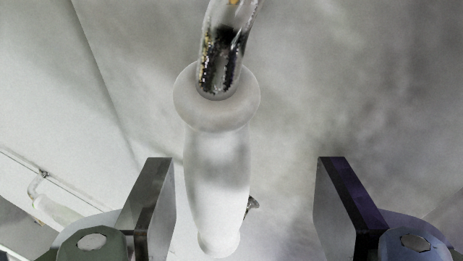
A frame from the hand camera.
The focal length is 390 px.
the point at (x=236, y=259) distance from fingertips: 18.1 cm.
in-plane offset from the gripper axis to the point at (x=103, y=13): Left by 4.3 cm; up by 4.8 cm.
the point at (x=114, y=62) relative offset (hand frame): Left by 4.6 cm; up by 2.9 cm; forward by 3.8 cm.
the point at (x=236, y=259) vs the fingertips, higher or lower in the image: Lower.
